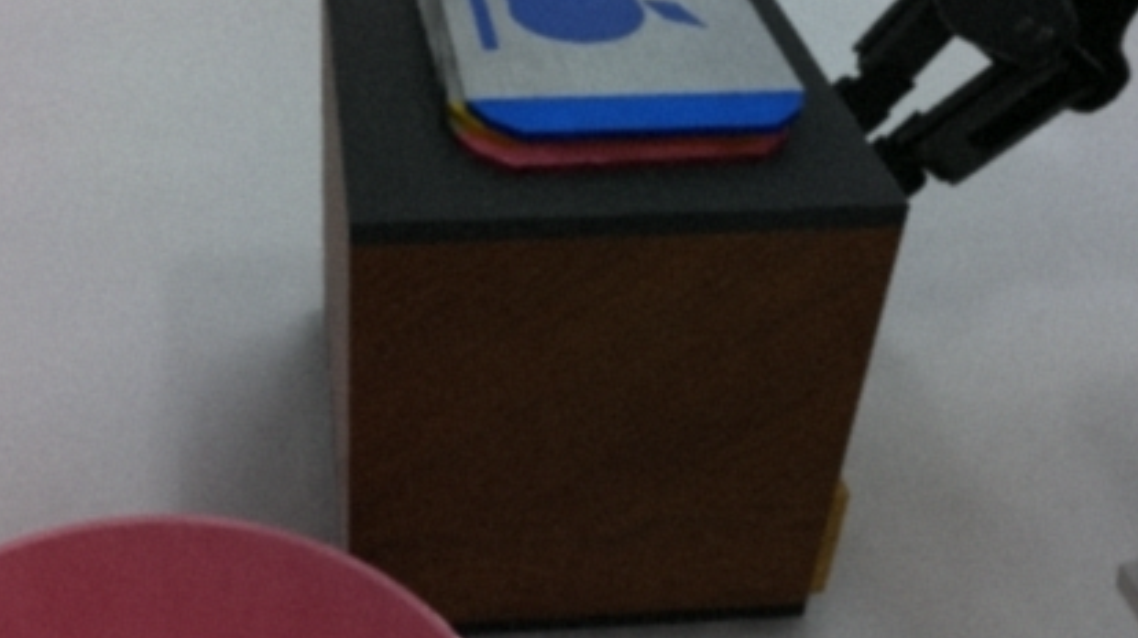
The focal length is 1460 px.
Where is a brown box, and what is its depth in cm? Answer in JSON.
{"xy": [507, 496], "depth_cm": 34.9}
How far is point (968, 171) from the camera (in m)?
0.402
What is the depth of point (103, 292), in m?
0.494
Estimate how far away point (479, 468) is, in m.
0.344
